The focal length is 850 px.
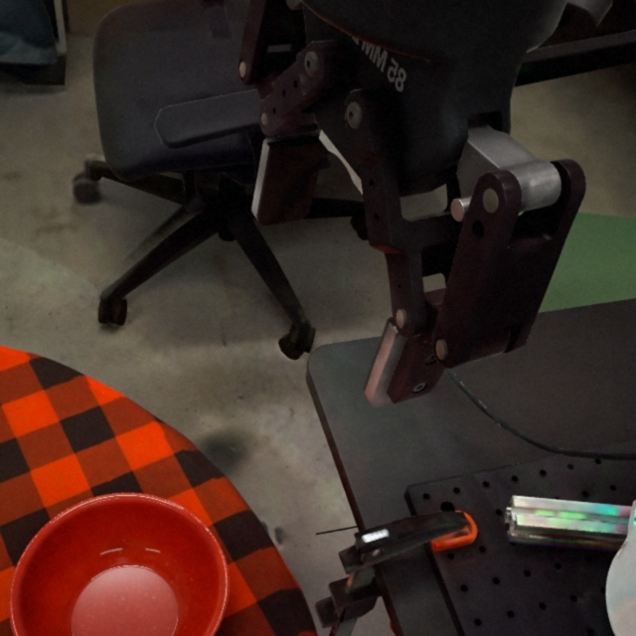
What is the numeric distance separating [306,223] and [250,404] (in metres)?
0.58

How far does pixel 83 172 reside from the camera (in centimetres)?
217.7

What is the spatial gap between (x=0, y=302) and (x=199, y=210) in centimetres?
51.8

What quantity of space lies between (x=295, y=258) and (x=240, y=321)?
244 millimetres

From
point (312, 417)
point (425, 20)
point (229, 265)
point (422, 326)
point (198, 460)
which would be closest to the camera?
point (425, 20)

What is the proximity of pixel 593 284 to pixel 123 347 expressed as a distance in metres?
0.96

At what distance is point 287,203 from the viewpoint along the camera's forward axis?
0.32 m

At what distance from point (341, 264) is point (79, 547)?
55.68 inches

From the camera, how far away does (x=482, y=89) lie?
0.20m

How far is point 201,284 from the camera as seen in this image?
195.8cm

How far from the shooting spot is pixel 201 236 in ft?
6.16

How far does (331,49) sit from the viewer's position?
0.24m

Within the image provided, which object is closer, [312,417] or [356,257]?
[312,417]

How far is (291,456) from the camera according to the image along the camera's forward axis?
1.68 meters

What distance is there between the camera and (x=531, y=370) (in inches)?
30.44

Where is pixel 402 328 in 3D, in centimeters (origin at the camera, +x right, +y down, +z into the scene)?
(2.4, 0.3, 24.1)

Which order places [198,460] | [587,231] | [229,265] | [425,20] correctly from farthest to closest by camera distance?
1. [229,265]
2. [587,231]
3. [198,460]
4. [425,20]

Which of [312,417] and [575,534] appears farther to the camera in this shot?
[312,417]

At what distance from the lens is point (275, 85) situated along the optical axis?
0.27 meters

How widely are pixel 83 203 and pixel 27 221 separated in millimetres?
144

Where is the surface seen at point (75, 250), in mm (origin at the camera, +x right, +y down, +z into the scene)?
(-568, -157, 1987)

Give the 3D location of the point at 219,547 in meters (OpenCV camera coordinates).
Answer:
(-0.078, 0.181, 0.672)

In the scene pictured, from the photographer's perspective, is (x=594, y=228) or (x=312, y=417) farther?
(x=312, y=417)
